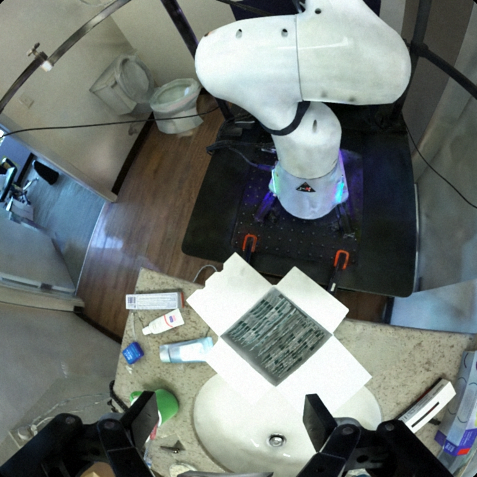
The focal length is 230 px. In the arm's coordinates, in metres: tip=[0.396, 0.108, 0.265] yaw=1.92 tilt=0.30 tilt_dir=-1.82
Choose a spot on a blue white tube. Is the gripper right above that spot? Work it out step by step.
Blue white tube: pixel (205, 344)
Going straight down, the gripper lands at: (272, 345)
Gap right in the picture ≈ -0.147 m
Gap up in the picture ≈ -0.015 m
Picture right, in the arm's axes = (cos(yaw), sin(yaw)) = (cos(1.92), sin(1.92)) = (-0.342, 0.940)
Picture up, in the arm's axes = (-sin(yaw), cos(yaw)) = (-0.940, -0.342)
Move = gap right × picture right + gap up × picture up = -0.147 × (-0.342, 0.940) + (-0.015) × (-0.940, -0.342) = (0.064, -0.133) m
Goal = tip + move = (0.396, 0.108) + (0.064, -0.133) = (0.460, -0.025) m
Length of the move = √(0.064² + (-0.133)²) = 0.148 m
Lined up (within 0.02 m)? 0.148 ≥ 0.02, so no
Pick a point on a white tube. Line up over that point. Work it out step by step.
White tube: pixel (176, 317)
Going straight down, the gripper lands at: (272, 345)
Gap right in the picture ≈ -0.216 m
Gap up in the picture ≈ 0.039 m
Picture right, in the arm's axes = (cos(yaw), sin(yaw)) = (cos(1.92), sin(1.92)) = (-0.342, 0.940)
Picture up, in the arm's axes = (-sin(yaw), cos(yaw)) = (-0.940, -0.342)
Move = gap right × picture right + gap up × picture up = -0.216 × (-0.342, 0.940) + 0.039 × (-0.940, -0.342) = (0.037, -0.216) m
Goal = tip + move = (0.396, 0.108) + (0.037, -0.216) = (0.433, -0.108) m
Length of the move = √(0.037² + (-0.216)²) = 0.219 m
Lined up already (within 0.02 m)? 0.219 ≥ 0.02, so no
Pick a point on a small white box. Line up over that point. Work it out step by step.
Small white box: pixel (417, 408)
Going straight down, the gripper lands at: (272, 345)
Gap right in the picture ≈ 0.287 m
Gap up in the picture ≈ -0.177 m
Picture right, in the arm's axes = (cos(yaw), sin(yaw)) = (cos(1.92), sin(1.92)) = (-0.342, 0.940)
Picture up, in the arm's axes = (-sin(yaw), cos(yaw)) = (-0.940, -0.342)
Move = gap right × picture right + gap up × picture up = 0.287 × (-0.342, 0.940) + (-0.177) × (-0.940, -0.342) = (0.068, 0.330) m
Goal = tip + move = (0.396, 0.108) + (0.068, 0.330) = (0.464, 0.438) m
Length of the move = √(0.068² + 0.330²) = 0.337 m
Lined up already (within 0.02 m)? 0.337 ≥ 0.02, so no
